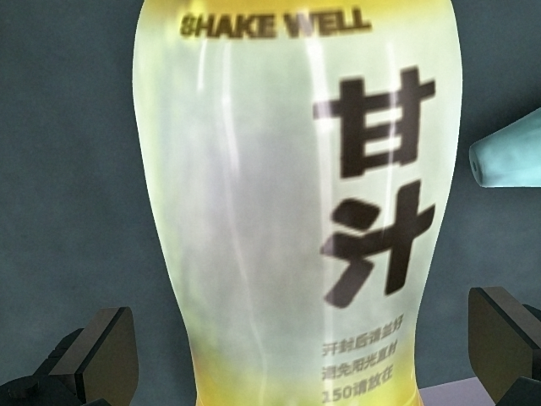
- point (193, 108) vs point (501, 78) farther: point (501, 78)
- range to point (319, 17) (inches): 3.6
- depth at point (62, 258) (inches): 7.4
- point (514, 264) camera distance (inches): 7.6
